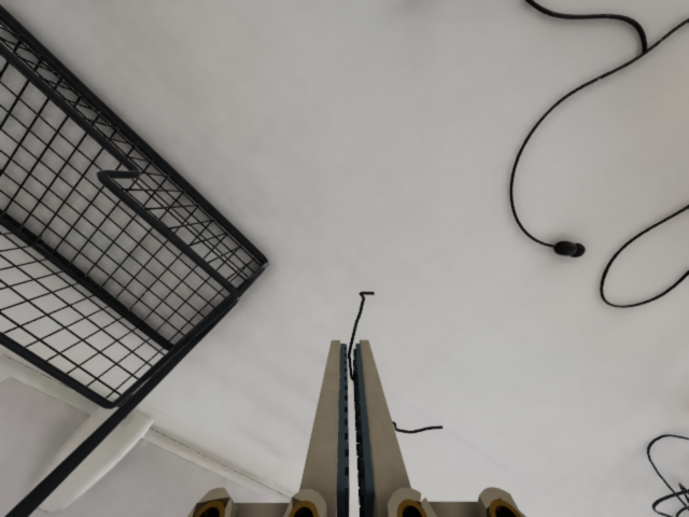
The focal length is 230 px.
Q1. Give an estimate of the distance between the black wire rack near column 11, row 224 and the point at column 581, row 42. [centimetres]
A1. About 38.8 centimetres, straight-line.

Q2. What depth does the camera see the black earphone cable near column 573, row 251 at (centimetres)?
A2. Depth: 15.8 centimetres.

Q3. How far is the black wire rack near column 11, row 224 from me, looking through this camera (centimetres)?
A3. The camera is 15.9 centimetres from the black wire rack near column 11, row 224.

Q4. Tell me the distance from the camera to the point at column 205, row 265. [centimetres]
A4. The depth is 11.3 centimetres.

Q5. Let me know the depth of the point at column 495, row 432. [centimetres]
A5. Roughly 22.0 centimetres from the viewpoint.

